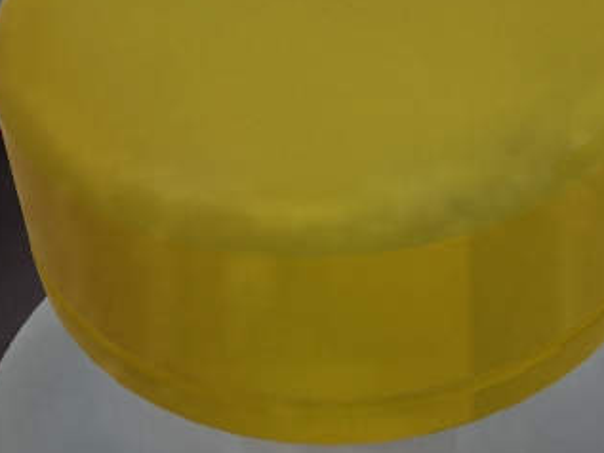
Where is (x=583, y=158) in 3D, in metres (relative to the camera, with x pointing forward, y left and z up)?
(0.065, -0.014, 0.003)

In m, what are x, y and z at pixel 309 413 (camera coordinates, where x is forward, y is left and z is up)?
(0.071, 0.000, -0.010)

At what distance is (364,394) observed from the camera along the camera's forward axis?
0.070 metres

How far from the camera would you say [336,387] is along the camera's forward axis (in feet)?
0.228

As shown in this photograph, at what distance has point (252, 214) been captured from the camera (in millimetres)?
63

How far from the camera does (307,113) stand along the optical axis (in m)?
0.068

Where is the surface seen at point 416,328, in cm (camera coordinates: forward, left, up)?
(6.7, -0.6, -0.5)

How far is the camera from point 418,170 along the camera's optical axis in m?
0.064

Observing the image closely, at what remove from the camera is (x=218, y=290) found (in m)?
0.066

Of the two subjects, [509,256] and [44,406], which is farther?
[44,406]

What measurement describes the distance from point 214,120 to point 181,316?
0.010 meters

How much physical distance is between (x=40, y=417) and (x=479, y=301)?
0.140ft

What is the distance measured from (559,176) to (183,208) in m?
0.018

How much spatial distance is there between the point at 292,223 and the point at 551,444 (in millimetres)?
30

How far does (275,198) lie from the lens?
0.210 feet

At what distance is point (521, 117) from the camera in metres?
0.067

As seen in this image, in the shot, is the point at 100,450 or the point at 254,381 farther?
the point at 100,450

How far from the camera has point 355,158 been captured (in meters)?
0.065

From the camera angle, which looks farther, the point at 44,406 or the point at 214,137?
the point at 44,406
